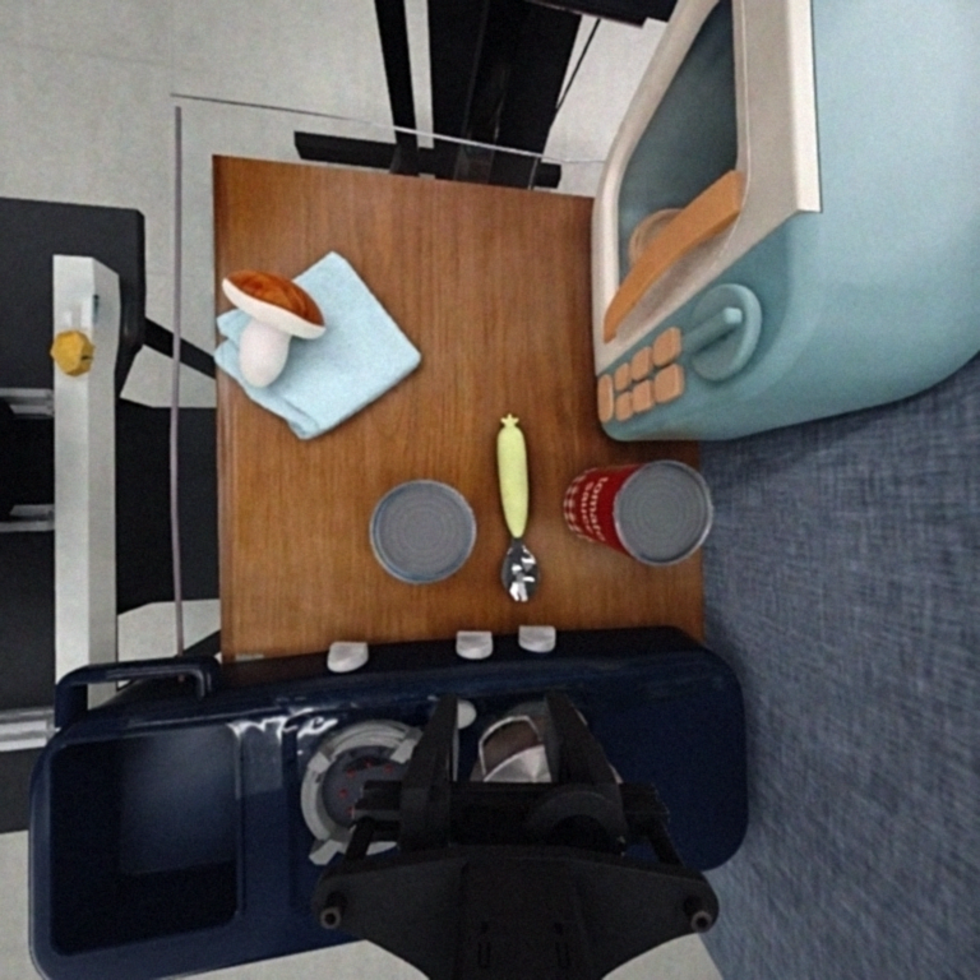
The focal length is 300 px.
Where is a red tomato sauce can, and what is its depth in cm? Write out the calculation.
Location: (665, 514)
Opposite edges: (638, 464), (638, 560)
Size in the image = 560 - 464 = 96 px
Physical size ≈ 5.9 cm
Depth = focal length × physical size / size in the image = 300 × 5.9 / 96 = 18.4 cm
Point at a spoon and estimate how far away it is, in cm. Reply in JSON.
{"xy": [514, 569], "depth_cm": 25.7}
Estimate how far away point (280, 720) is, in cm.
19.1
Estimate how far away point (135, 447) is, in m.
0.68
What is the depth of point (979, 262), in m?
0.12
